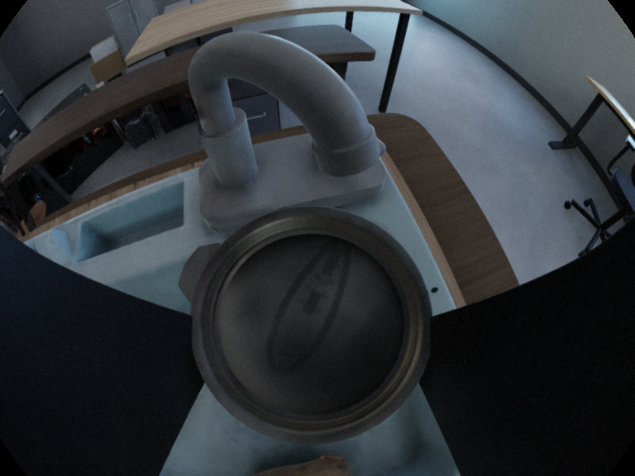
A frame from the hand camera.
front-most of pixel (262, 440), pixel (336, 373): Pixel (336, 373)
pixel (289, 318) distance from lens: 6.9 centimetres
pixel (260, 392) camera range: 6.3 centimetres
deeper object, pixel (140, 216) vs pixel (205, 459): Pixel (140, 216)
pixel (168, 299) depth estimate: 15.8 centimetres
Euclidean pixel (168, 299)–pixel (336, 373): 14.4 centimetres
